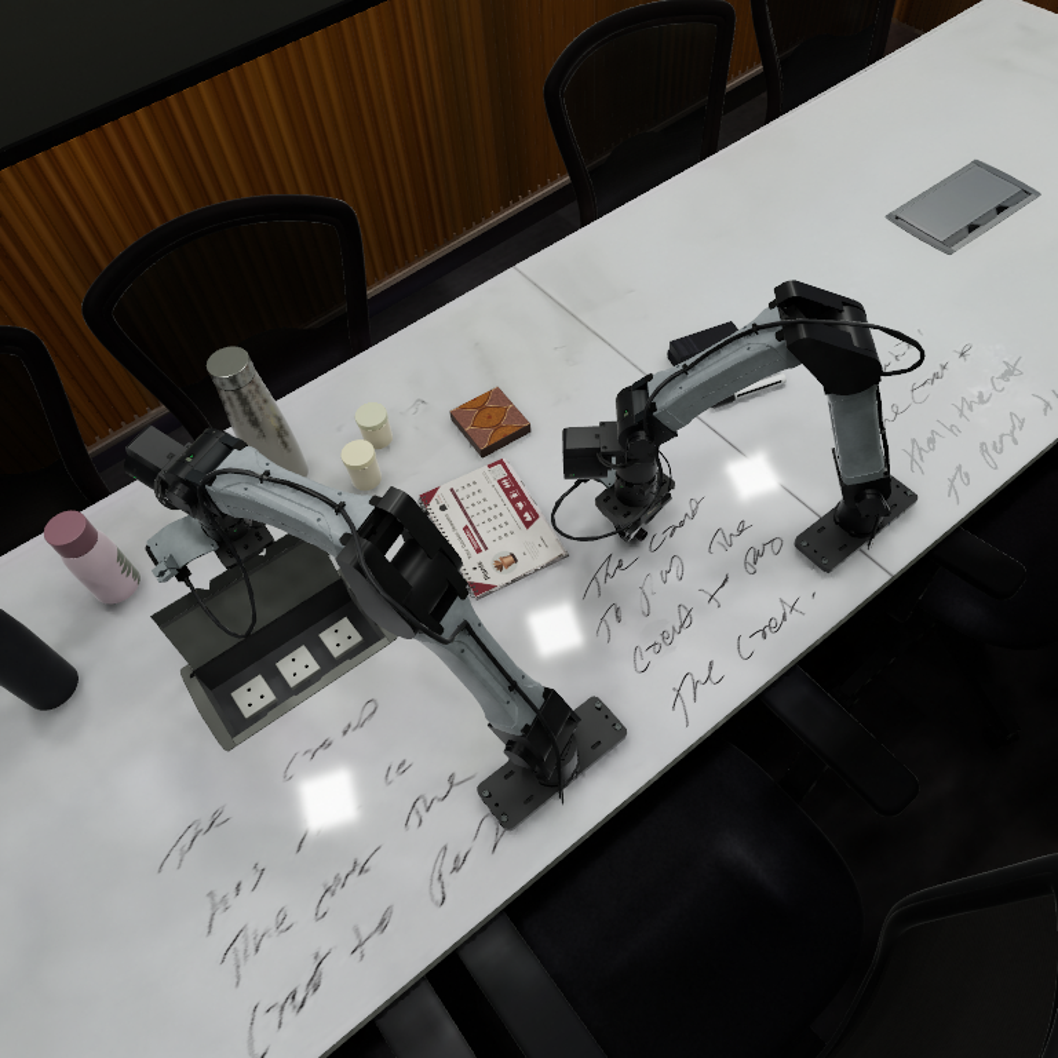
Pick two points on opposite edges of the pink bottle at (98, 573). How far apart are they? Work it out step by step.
Physical span ≈ 7.0 cm
Edges: (85, 586), (121, 551)
Span in the image = √((121 - 85)² + (586 - 551)²) = 50 px
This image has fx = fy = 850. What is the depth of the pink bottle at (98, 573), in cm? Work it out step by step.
Depth = focal length × physical span / span in the image = 850 × 7.0 / 50 = 119.0 cm
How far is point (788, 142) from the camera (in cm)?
181.3
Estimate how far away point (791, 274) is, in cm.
158.7
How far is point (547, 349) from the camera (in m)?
1.521
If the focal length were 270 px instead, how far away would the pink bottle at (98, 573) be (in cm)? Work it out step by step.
Depth = focal length × physical span / span in the image = 270 × 7.0 / 50 = 37.8 cm
